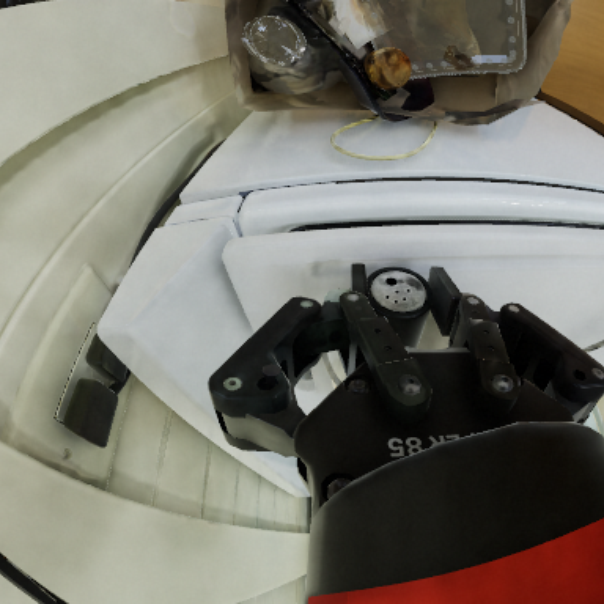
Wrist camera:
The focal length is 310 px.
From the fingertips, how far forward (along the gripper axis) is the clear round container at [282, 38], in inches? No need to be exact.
4 inches

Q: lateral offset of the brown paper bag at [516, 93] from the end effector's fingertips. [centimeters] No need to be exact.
right by 14 centimeters

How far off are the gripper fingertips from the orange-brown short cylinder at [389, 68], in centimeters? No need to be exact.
24 centimeters

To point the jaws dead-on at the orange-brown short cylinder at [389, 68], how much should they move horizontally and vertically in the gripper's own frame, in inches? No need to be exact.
right by 1 inch / up by 6 inches

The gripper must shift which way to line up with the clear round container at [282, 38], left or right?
left

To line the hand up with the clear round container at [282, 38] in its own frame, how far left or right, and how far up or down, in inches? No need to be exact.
left by 3 inches / up by 6 inches

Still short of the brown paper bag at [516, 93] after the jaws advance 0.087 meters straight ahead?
yep

